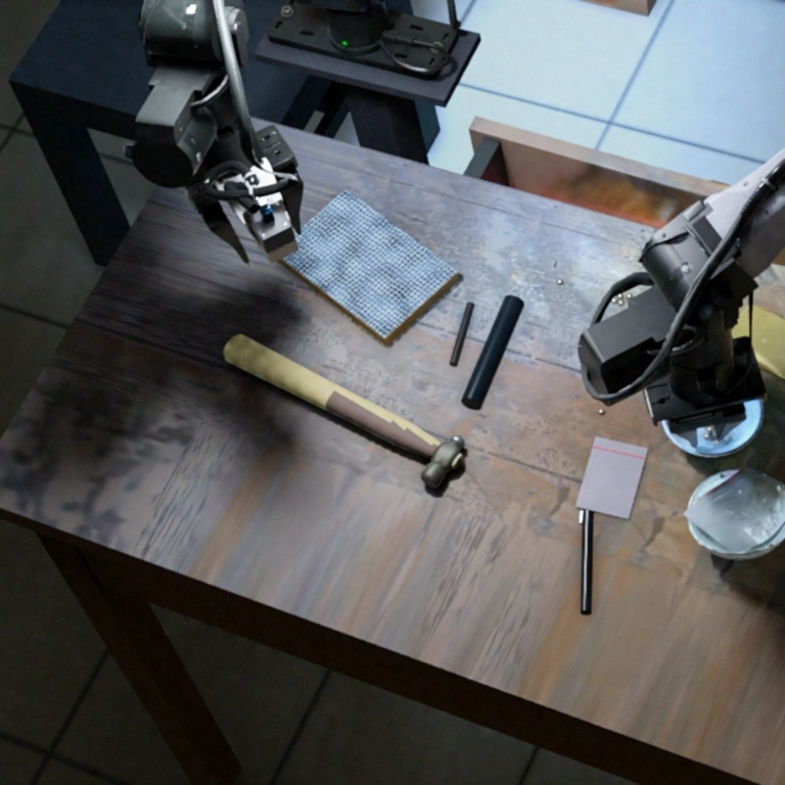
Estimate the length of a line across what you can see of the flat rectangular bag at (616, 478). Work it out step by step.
True span ≈ 5.0 cm
Edge pixels: (585, 470), (637, 484)
Apparent span = √((637 - 585)² + (484 - 470)²) = 54 px
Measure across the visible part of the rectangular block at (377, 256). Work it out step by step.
True span ≈ 10.4 cm
Edge pixels: (337, 308), (399, 228)
Apparent span = √((399 - 337)² + (308 - 228)²) = 101 px
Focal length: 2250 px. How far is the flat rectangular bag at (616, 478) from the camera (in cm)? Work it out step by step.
Depth = focal length × true span / apparent span = 2250 × 5.0 / 54 = 208.3 cm
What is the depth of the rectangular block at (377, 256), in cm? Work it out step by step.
Depth = focal length × true span / apparent span = 2250 × 10.4 / 101 = 231.7 cm
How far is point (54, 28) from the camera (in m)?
2.94
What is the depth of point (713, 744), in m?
1.89
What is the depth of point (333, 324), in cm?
218.8
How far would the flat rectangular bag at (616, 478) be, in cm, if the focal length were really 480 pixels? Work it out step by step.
Depth = focal length × true span / apparent span = 480 × 5.0 / 54 = 44.4 cm
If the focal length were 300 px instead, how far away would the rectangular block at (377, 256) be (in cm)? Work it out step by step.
Depth = focal length × true span / apparent span = 300 × 10.4 / 101 = 30.9 cm
